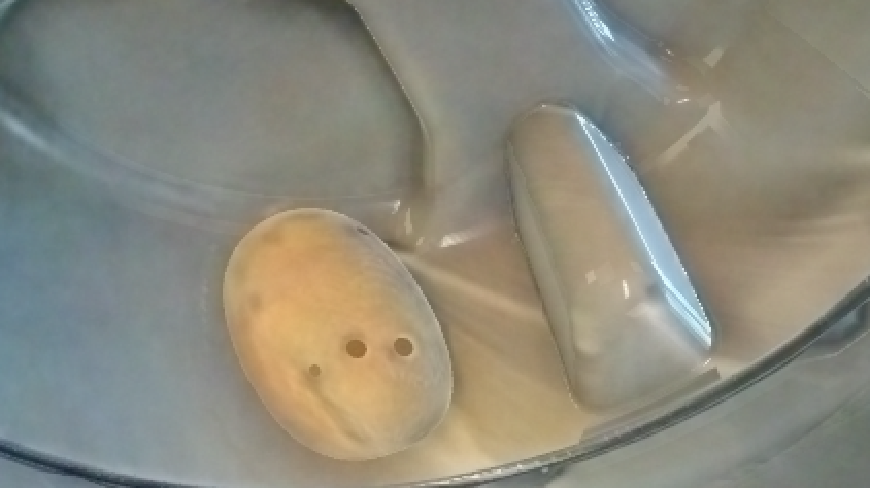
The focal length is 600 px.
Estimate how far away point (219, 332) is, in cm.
14.1
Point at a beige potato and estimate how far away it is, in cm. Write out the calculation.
Location: (367, 330)
Edges: (253, 386), (416, 284)
Size in pixels = sqrt((416 - 253)^2 + (386 - 284)^2) = 192 px
Real size ≈ 3.8 cm
Distance = focal length * real size / size in pixels = 600 * 3.8 / 192 = 11.9 cm
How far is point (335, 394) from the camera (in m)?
0.105
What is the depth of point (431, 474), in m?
0.120
